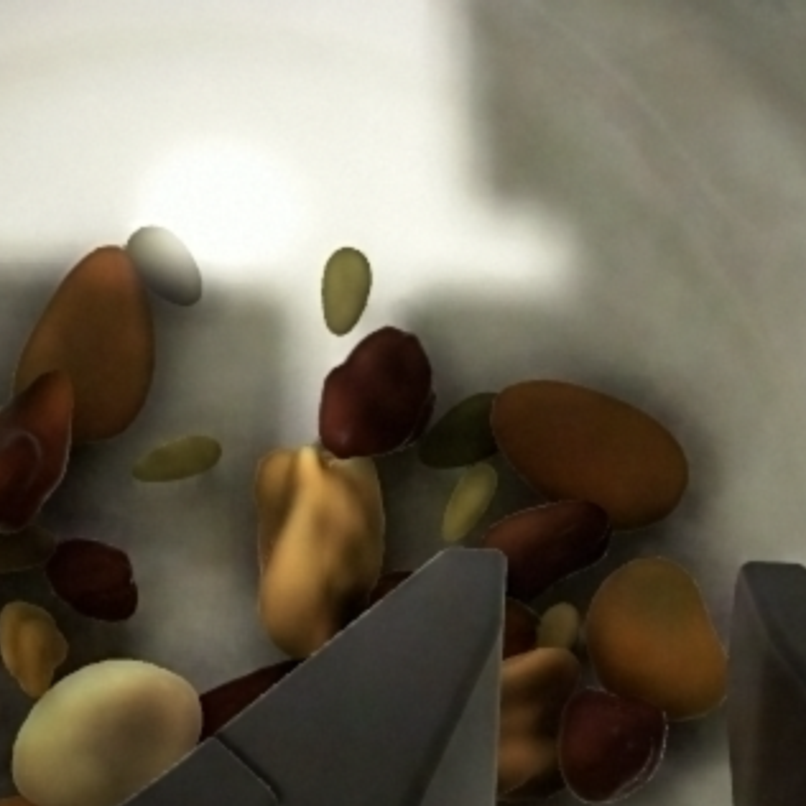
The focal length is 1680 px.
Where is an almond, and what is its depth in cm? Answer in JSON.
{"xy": [105, 302], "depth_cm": 17.2}
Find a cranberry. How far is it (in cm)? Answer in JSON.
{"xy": [19, 470], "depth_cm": 16.3}
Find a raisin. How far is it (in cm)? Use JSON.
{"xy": [85, 567], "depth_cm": 17.0}
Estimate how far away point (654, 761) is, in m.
0.165
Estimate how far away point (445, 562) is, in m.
0.105
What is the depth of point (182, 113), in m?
0.173
